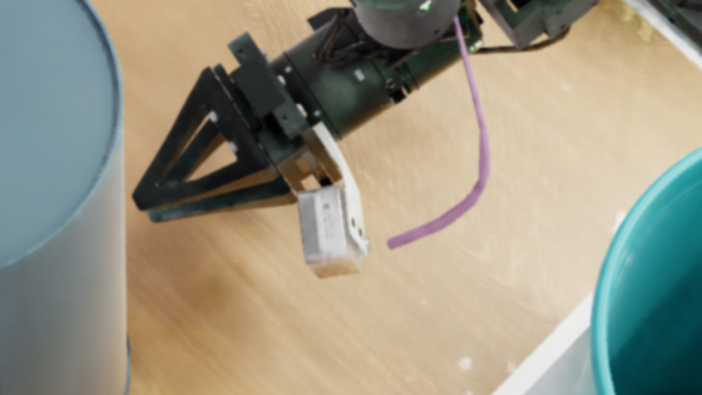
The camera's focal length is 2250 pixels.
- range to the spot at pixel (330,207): 1.175 metres
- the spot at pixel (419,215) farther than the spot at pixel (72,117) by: 0.327 metres
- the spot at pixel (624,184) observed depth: 1.346 metres
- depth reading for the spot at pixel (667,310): 1.144 metres
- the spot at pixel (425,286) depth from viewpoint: 1.296 metres
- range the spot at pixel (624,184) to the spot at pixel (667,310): 0.213 metres
